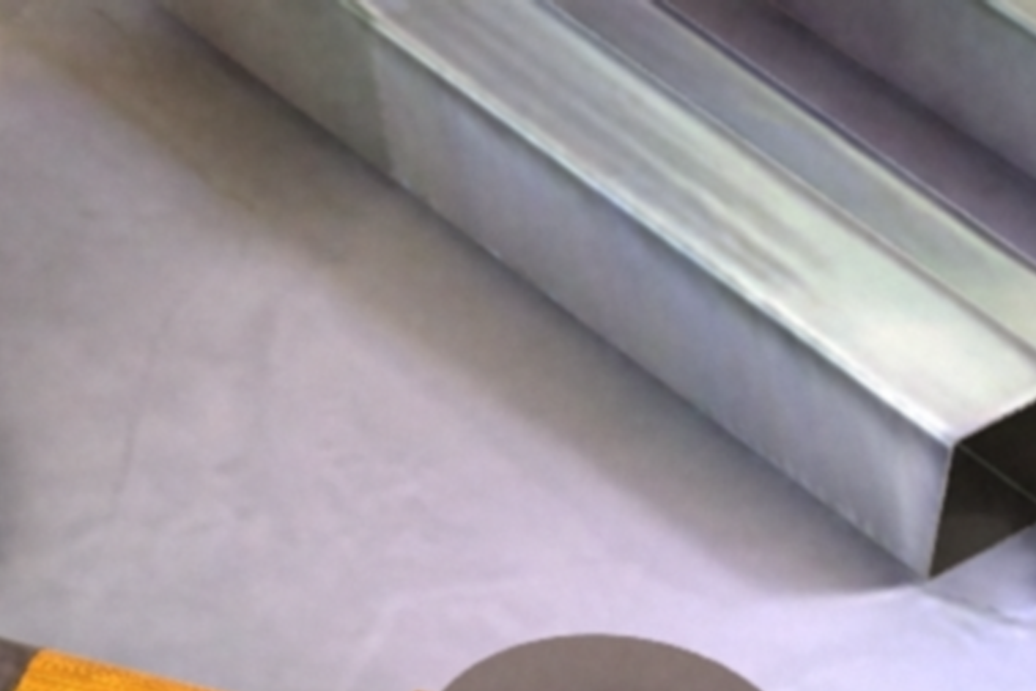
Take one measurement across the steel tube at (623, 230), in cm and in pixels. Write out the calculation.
Real span ≈ 6.4 cm
Edges: (565, 309), (711, 115)
Span in the image = √((711 − 565)² + (309 − 115)²) = 243 px
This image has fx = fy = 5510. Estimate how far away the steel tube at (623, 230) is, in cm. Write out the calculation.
Distance = focal length × real span / span in the image = 5510 × 6.4 / 243 = 145.1 cm
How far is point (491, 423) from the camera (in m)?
1.45
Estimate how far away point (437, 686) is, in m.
1.37
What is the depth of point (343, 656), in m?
1.38
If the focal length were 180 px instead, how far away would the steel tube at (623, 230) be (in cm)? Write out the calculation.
Distance = focal length × real span / span in the image = 180 × 6.4 / 243 = 4.7 cm
